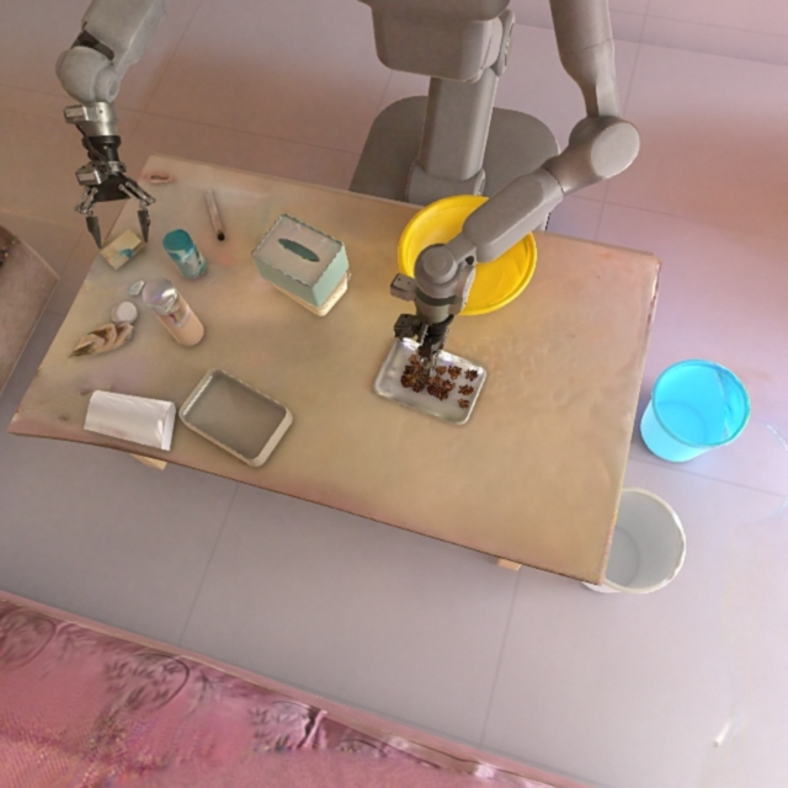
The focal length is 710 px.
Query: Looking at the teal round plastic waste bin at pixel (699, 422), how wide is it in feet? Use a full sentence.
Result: To fit around the teal round plastic waste bin at pixel (699, 422), the fingers should spread 0.9 feet.
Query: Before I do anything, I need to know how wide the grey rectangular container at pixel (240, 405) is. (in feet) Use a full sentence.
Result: The span of the grey rectangular container at pixel (240, 405) from edge to edge is 0.5 feet.
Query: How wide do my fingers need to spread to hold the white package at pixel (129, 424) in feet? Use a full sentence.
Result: Edge to edge, the white package at pixel (129, 424) spans 0.3 feet.
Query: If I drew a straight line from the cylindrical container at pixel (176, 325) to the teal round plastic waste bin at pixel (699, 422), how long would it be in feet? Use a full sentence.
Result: The straight-line distance between the cylindrical container at pixel (176, 325) and the teal round plastic waste bin at pixel (699, 422) is 4.6 feet.
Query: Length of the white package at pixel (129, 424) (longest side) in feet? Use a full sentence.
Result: End to end, the white package at pixel (129, 424) spans about 0.6 feet.
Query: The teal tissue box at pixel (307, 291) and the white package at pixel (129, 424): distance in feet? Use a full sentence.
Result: The estimated distance from the white package at pixel (129, 424) to the teal tissue box at pixel (307, 291) is 1.5 feet.
